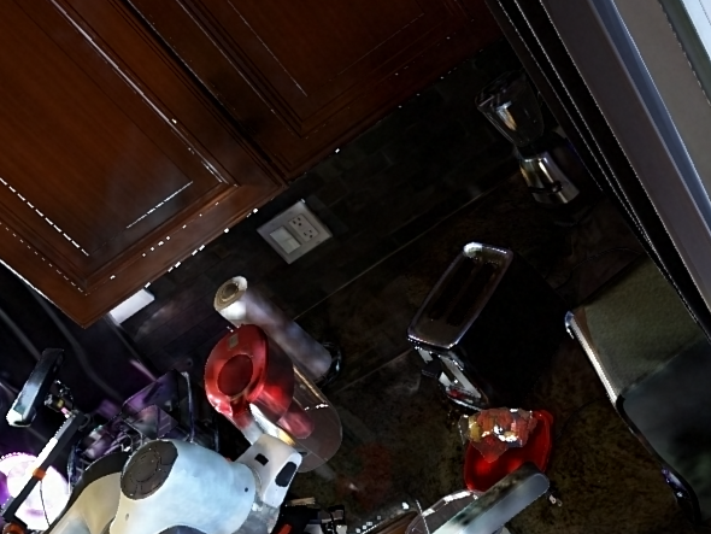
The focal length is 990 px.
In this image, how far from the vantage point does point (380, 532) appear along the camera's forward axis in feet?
5.85

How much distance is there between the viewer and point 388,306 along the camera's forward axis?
2.09 metres

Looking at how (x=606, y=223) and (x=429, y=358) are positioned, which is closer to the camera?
(x=429, y=358)

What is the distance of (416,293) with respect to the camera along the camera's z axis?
206.1 centimetres

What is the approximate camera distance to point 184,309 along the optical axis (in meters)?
2.19

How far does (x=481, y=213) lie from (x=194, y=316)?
0.67m

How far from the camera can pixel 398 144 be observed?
203.6 cm

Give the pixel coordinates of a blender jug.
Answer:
[518, 99]

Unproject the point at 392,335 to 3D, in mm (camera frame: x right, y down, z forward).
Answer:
(76, 141, 2020)

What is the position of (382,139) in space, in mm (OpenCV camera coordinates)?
(56, -262, 2023)

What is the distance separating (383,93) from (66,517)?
0.77 metres

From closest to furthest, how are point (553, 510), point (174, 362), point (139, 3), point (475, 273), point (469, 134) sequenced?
point (139, 3) < point (553, 510) < point (475, 273) < point (469, 134) < point (174, 362)

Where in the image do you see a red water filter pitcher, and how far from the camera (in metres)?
(301,426), 1.813 metres

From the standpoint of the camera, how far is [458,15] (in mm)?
1478

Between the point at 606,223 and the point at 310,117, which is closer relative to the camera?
the point at 310,117

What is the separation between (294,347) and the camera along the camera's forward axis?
2.00 metres

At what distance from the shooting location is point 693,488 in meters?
1.28

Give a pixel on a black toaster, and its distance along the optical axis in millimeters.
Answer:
(507, 323), 1659 millimeters

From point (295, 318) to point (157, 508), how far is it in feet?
3.98

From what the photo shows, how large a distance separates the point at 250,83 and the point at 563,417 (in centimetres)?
74.2
